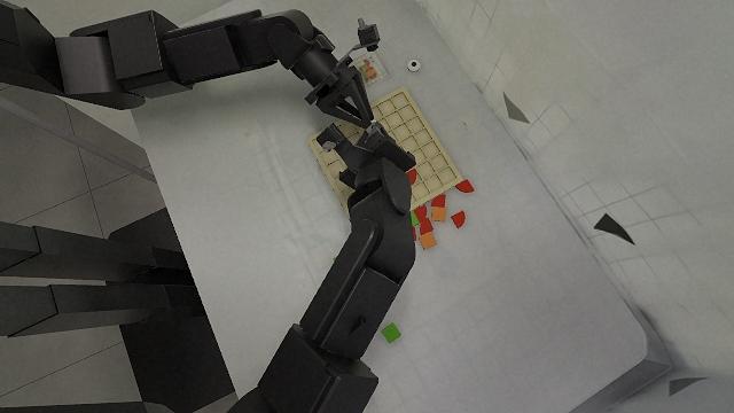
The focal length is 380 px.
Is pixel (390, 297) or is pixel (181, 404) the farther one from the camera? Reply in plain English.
Pixel (181, 404), by depth.
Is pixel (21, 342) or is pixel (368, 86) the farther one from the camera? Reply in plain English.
Pixel (21, 342), by depth.
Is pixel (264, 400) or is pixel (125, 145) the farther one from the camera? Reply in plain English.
Pixel (125, 145), by depth.
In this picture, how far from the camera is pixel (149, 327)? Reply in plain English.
45.3 in from the camera.
